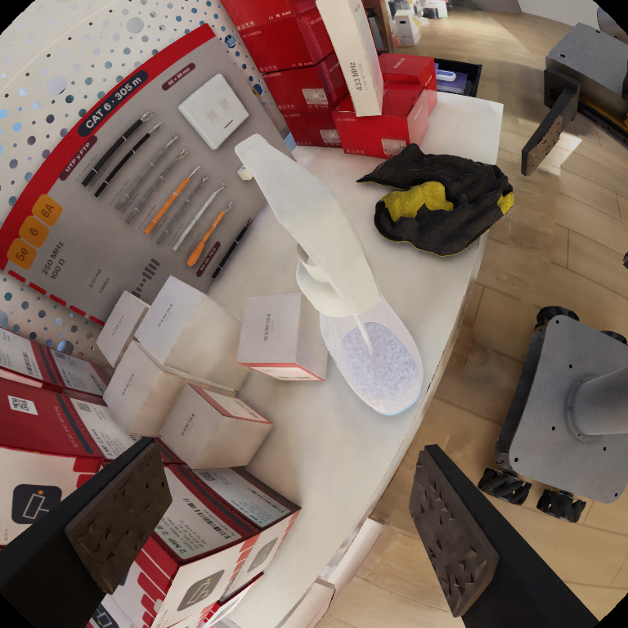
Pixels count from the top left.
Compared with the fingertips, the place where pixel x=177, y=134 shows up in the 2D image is higher.
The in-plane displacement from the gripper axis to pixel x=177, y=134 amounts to 16.6 cm to the left and 26.6 cm up.
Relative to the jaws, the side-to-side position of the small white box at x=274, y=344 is 2.5 cm to the left.
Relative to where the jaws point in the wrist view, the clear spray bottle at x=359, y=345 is 3.3 cm up.
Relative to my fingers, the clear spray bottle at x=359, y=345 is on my right.
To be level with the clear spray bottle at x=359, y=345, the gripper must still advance 6.3 cm.
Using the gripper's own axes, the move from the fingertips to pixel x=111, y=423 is 18.3 cm to the left, 6.2 cm down and 13.3 cm forward.
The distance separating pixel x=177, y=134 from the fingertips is 39.3 cm.
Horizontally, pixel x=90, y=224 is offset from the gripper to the left.
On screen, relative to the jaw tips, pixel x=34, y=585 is lower.
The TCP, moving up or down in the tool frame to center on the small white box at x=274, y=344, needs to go 1.4 cm up.
